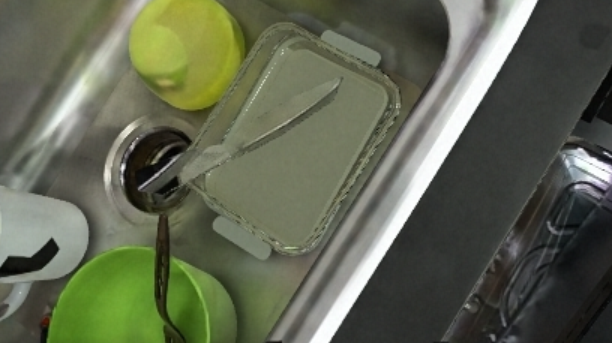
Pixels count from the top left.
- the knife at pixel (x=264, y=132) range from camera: 0.488m
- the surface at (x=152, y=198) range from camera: 0.591m
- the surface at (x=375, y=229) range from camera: 0.323m
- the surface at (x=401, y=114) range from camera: 0.469m
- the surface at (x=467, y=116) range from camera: 0.318m
